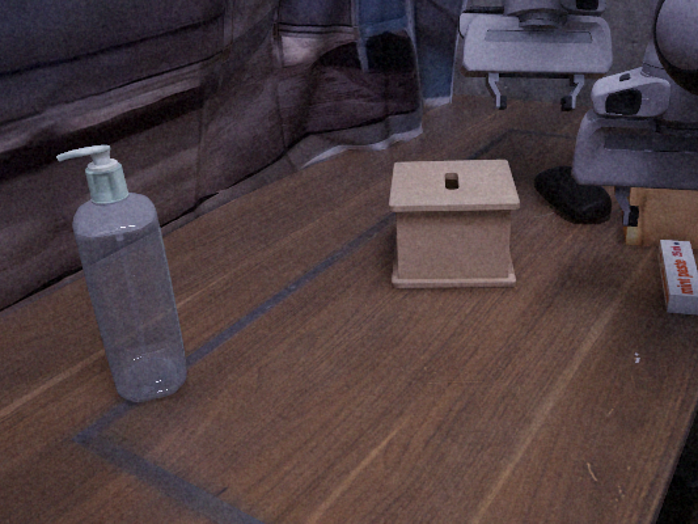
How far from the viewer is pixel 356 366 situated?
722 millimetres

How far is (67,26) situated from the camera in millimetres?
752

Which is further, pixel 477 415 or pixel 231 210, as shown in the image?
pixel 231 210

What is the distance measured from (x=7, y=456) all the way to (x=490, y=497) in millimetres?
424

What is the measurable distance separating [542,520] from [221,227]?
2.223ft

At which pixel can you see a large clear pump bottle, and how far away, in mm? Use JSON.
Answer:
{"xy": [134, 291], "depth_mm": 633}

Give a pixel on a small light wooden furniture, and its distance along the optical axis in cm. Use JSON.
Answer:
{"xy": [440, 229], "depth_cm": 82.7}

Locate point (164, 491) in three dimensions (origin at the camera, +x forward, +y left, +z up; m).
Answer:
(0.583, 0.151, -0.189)

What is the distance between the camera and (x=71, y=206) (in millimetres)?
870

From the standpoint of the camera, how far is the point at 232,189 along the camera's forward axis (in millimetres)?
1150

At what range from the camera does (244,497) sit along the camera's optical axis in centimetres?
57.1

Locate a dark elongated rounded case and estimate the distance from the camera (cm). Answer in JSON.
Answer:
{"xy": [555, 178], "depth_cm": 105.5}

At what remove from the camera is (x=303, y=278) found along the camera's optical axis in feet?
2.953

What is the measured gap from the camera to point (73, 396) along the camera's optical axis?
70.9 cm

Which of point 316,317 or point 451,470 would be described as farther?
point 316,317

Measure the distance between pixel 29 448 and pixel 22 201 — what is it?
11.91 inches

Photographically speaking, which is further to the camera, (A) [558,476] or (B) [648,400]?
(B) [648,400]

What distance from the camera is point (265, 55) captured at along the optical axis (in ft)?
3.775

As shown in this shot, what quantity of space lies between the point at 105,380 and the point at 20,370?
0.103 meters

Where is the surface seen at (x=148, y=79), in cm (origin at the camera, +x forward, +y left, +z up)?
(87.7, 24.7, 22.6)
